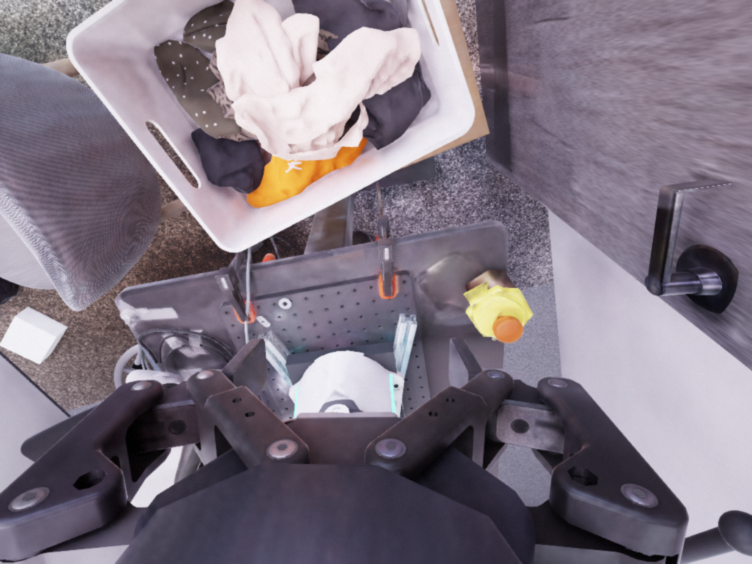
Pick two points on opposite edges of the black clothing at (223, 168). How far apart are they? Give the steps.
Actual size ~ 7.2 cm
Edges: (220, 186), (230, 139)
Apparent size = sqrt((230 - 220)**2 + (186 - 139)**2) = 48 px
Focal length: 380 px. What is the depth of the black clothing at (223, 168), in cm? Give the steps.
Distance = focal length * actual size / apparent size = 380 * 7.2 / 48 = 57.0 cm
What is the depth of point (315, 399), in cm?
53.1
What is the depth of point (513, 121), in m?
0.959
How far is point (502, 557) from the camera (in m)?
0.050
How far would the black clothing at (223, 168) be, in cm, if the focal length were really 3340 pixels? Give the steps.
Distance = focal length * actual size / apparent size = 3340 * 7.2 / 48 = 501.0 cm
